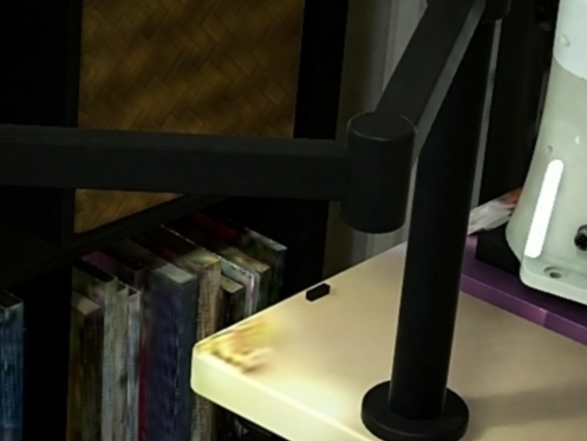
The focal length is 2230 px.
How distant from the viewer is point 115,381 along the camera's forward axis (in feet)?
7.65

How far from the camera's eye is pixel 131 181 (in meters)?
1.03

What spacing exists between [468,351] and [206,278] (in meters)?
0.89

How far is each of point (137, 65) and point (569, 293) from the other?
0.72 m

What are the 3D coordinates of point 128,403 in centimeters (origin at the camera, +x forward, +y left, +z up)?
(236.0, 17.5, -19.4)

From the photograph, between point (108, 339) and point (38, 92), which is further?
point (108, 339)

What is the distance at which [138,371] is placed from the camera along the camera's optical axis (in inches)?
92.67

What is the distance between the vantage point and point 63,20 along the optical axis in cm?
201.0

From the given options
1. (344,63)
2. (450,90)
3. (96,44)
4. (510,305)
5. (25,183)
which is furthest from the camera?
(344,63)

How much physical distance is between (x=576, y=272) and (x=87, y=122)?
701 mm

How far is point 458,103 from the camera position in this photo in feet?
4.22

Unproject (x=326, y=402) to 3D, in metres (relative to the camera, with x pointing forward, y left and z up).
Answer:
(1.414, -0.021, -0.115)

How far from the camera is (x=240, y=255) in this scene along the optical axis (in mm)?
2430

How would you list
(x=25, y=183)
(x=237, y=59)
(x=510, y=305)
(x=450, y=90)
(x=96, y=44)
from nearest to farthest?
1. (x=25, y=183)
2. (x=450, y=90)
3. (x=510, y=305)
4. (x=96, y=44)
5. (x=237, y=59)

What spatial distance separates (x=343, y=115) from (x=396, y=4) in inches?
7.87

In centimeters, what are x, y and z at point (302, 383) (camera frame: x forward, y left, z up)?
(143.3, -0.6, -10.5)

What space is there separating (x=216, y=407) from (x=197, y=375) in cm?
99.2

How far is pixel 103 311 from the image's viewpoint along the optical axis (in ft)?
7.39

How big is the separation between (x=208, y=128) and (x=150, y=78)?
0.365 ft

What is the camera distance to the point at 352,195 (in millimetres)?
1032

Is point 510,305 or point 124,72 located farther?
point 124,72

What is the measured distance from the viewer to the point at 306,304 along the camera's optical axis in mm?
1530

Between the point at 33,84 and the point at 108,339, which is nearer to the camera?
the point at 33,84
